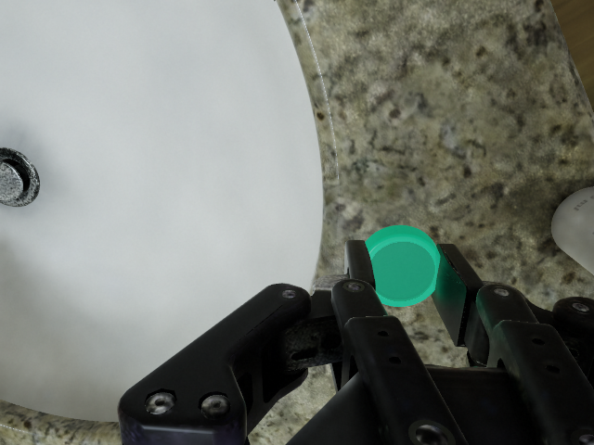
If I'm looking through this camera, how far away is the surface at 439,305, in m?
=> Approx. 0.154 meters
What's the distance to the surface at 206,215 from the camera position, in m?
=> Approx. 0.363 meters
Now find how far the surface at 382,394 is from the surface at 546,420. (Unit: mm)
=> Approx. 27 millimeters
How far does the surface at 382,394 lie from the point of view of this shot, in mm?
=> Approx. 77 millimeters
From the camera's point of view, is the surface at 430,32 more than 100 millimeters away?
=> Yes
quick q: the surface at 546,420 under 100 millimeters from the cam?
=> Yes
